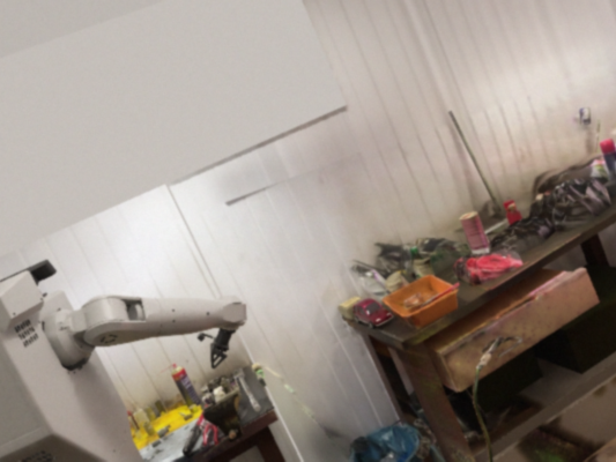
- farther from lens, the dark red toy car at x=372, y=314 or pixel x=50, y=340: dark red toy car at x=372, y=314
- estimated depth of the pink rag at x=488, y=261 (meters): 2.13
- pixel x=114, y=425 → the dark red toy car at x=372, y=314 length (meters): 1.11
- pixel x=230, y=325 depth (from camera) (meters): 1.60
